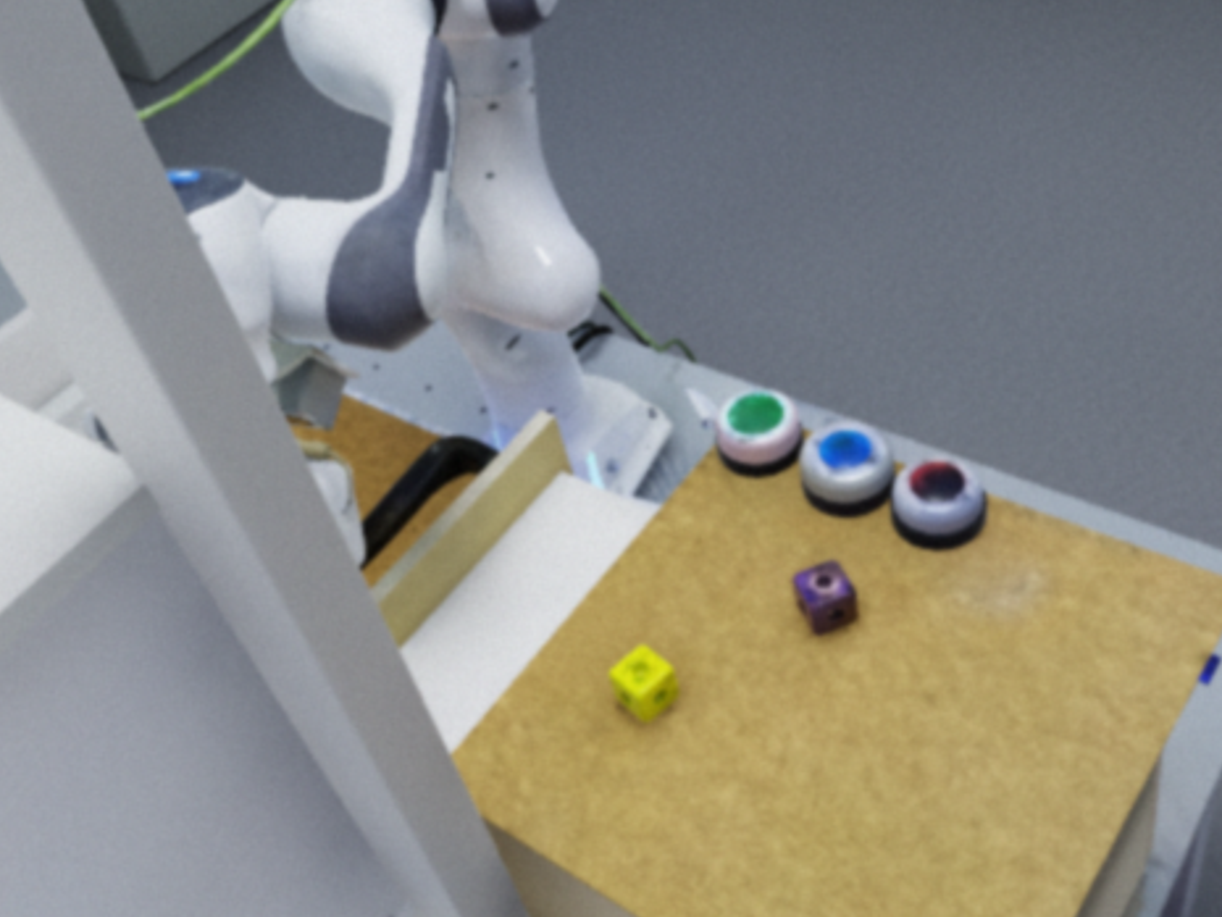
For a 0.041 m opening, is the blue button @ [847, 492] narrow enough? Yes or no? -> no
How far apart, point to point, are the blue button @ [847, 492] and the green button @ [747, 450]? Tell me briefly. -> roughly 0.090 m
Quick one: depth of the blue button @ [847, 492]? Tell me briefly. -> 1.068 m from the camera.
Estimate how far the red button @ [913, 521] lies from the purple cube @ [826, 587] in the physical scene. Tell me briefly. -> 0.085 m
